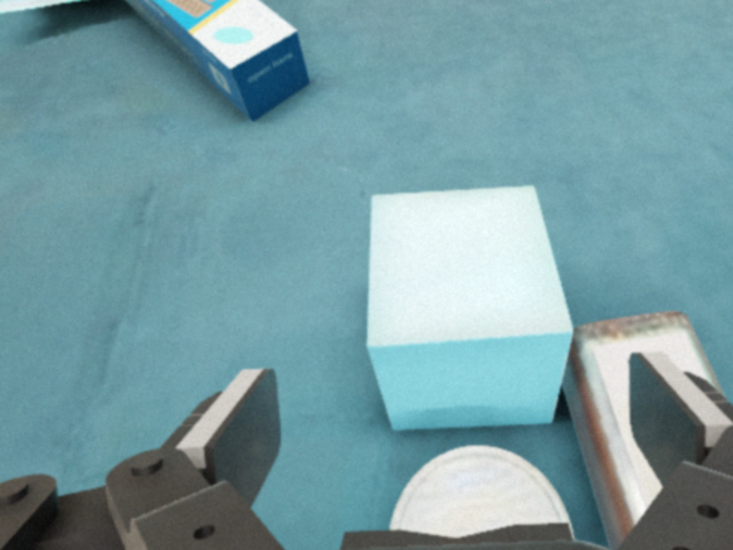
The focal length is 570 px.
| the light blue cube offset left or right of the fingertips | 0.3 centimeters left |
| lateral correction for the blue cookie box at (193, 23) | left |
| hand lateral shift for the point at (85, 393) | 16.4 centimeters left |
| gripper lateral delta to the point at (442, 202) | 0.3 centimeters left |
| the light blue cube forward distance from tips along the tool axis | 6.4 centimeters |
